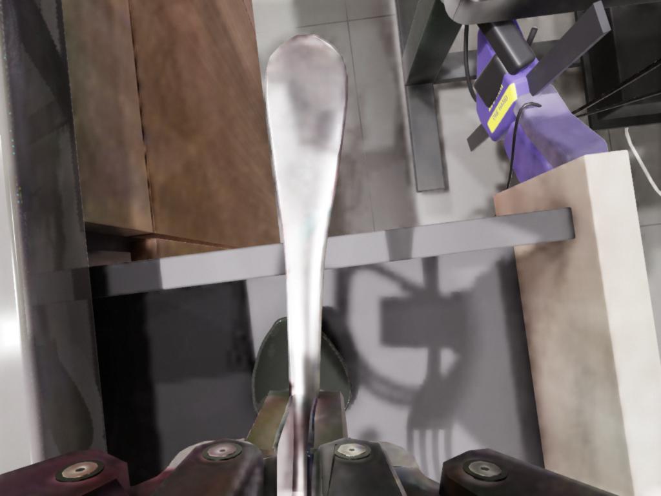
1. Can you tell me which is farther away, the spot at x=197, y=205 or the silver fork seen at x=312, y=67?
The spot at x=197, y=205
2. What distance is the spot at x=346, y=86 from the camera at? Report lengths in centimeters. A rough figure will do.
About 11 centimeters
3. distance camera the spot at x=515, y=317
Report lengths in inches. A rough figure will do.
About 10 inches
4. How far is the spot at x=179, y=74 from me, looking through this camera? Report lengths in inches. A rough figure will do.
About 15 inches
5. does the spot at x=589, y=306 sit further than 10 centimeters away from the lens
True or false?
True
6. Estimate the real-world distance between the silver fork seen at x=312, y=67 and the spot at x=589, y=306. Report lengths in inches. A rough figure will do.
About 6 inches
